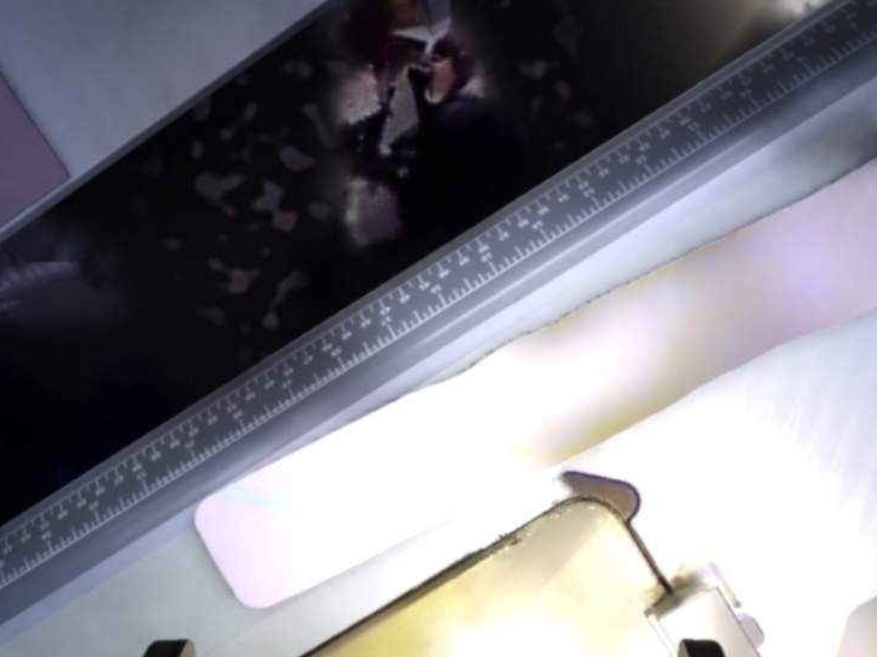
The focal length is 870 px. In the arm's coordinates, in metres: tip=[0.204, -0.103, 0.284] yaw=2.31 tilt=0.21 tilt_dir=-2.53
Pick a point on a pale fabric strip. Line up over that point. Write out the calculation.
Pale fabric strip: pixel (260, 539)
Going straight down, the gripper lands at: (452, 424)
Gap right in the picture ≈ -0.085 m
Gap up in the picture ≈ -0.050 m
Picture right, in the arm's axes = (cos(yaw), sin(yaw)) = (cos(2.31), sin(2.31)) = (-0.674, 0.739)
Picture up, in the arm's axes = (-sin(yaw), cos(yaw)) = (-0.739, -0.674)
Move = gap right * picture right + gap up * picture up = -0.085 * (-0.674, 0.739) + (-0.050) * (-0.739, -0.674) = (0.094, -0.029) m
Target = tip + move = (0.204, -0.103) + (0.094, -0.029) = (0.298, -0.132) m
Distance to move = sqrt(0.094^2 + (-0.029)^2) = 0.098 m
Already lined up (within 0.02 m)? 0.098 >= 0.02, so no
